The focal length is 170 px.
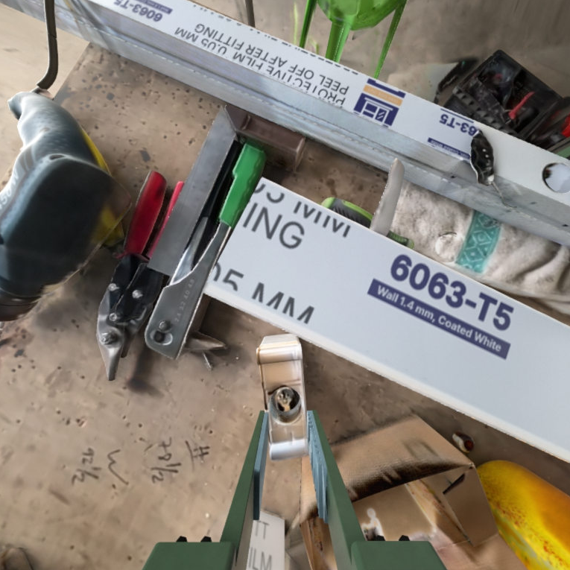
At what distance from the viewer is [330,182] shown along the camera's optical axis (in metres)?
0.220

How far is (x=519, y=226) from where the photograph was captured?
0.670ft

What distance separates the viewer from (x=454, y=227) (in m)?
0.205

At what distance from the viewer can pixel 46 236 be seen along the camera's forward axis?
15.1cm

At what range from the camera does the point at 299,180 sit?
0.219 m

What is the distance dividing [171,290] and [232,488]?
0.227 m

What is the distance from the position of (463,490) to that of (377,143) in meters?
0.326

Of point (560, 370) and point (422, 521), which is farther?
point (422, 521)

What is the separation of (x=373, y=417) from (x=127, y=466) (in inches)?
11.07

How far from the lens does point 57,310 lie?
0.202 m

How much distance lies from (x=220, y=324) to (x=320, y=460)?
0.507 feet

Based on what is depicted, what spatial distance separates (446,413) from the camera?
0.197 m

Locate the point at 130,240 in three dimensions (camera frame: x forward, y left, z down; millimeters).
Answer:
(187, 170, -49)

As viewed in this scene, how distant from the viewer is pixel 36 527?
182mm

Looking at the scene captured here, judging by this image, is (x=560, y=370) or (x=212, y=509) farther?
(x=212, y=509)

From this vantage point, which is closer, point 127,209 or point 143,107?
point 127,209

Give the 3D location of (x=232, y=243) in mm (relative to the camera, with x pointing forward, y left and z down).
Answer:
(66, 21, -16)
